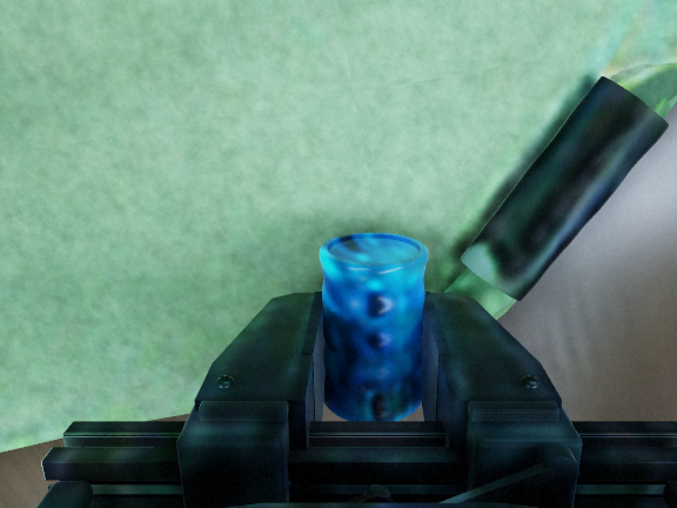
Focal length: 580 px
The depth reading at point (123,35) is 12.1 cm.
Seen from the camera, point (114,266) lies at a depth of 13.8 cm.
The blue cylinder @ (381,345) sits 11.4 cm from the camera.
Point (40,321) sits 14.4 cm from the camera.
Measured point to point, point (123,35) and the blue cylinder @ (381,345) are 8.3 cm apart.
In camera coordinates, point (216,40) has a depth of 12.1 cm.
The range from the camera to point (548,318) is 14.2 cm.
